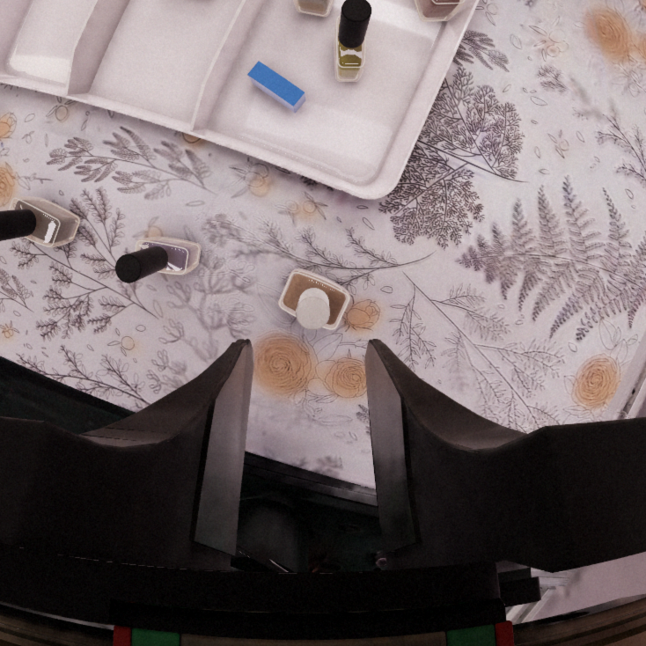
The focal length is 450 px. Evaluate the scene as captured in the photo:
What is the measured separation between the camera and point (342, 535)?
289 mm

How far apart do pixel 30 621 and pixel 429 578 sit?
0.036 meters

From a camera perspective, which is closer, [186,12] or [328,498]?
[186,12]

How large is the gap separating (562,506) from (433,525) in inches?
1.77

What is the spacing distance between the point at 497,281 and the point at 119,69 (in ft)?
0.840

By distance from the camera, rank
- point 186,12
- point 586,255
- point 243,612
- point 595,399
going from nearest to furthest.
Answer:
point 243,612
point 186,12
point 586,255
point 595,399

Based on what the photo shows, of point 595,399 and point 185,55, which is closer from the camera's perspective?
point 185,55

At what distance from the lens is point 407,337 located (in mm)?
265

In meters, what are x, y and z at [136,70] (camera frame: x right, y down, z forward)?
(-0.107, -0.145, 0.218)

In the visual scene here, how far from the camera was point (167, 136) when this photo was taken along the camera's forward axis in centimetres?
23.2

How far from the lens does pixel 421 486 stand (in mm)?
81

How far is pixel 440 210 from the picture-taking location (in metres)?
0.245

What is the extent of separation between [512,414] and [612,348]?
0.284ft

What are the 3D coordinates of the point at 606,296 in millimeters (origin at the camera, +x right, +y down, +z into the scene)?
(186, -20, 258)

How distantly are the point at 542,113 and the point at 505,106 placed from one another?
0.081 feet

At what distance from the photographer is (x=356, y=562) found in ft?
0.973

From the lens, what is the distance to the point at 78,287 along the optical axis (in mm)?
254

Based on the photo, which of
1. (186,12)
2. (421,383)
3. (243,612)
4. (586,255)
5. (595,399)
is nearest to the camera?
(243,612)

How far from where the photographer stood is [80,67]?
19.8 centimetres

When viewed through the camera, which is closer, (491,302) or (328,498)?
(491,302)

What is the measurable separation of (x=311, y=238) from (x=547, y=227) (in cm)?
14.2

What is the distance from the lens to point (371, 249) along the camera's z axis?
25.1cm

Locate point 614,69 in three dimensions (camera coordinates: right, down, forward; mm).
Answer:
(185, -166, 218)
